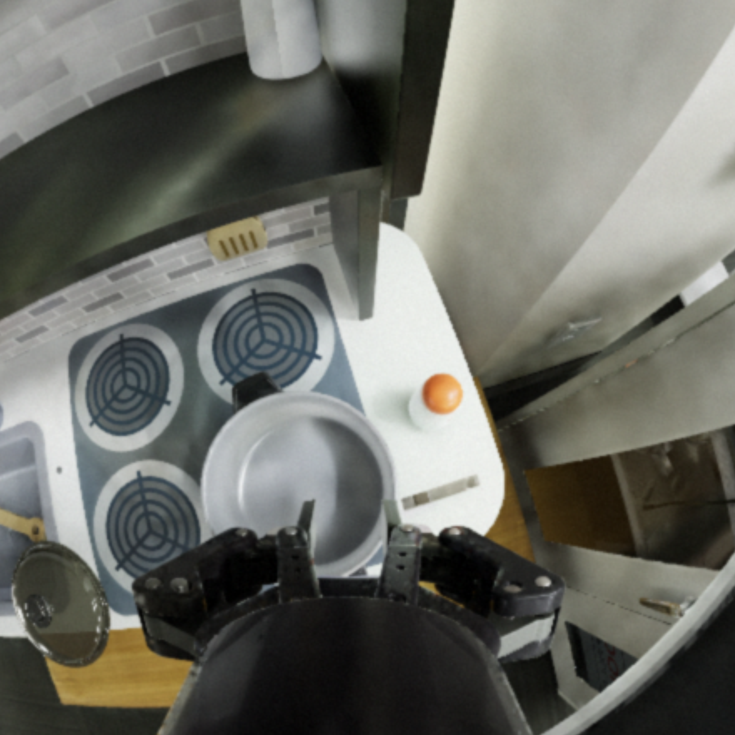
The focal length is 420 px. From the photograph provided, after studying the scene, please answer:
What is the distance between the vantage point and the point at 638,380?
493 mm

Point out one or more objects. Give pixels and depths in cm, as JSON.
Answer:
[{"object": "dark lid", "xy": [67, 635], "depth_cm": 22.8}, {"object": "white bottle", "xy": [288, 12], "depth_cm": 12.4}, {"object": "white shaker", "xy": [436, 403], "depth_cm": 26.5}, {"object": "wooden spoon", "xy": [7, 518], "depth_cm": 32.7}]

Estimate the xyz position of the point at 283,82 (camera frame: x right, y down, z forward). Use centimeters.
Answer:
(-3.7, -13.0, 15.6)

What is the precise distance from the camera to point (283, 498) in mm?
295

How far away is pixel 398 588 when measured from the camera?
105 mm

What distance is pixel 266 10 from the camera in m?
0.121

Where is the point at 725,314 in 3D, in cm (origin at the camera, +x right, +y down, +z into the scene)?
(37.5, -6.1, 32.1)

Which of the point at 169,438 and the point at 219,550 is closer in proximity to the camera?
the point at 219,550

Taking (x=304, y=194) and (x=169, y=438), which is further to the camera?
(x=169, y=438)

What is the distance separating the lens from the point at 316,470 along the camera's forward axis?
30.2cm

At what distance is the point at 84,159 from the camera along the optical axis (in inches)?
5.67

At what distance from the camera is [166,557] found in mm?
279

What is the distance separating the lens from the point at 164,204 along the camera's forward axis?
133 millimetres

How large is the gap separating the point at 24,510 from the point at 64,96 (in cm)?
43.2

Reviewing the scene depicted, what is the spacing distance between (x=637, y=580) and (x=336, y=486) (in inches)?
24.12

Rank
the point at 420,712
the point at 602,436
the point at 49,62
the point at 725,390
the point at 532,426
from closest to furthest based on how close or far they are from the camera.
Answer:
the point at 420,712 < the point at 49,62 < the point at 725,390 < the point at 602,436 < the point at 532,426

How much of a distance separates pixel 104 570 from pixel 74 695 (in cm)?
85.4

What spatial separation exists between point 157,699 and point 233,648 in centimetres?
98.2
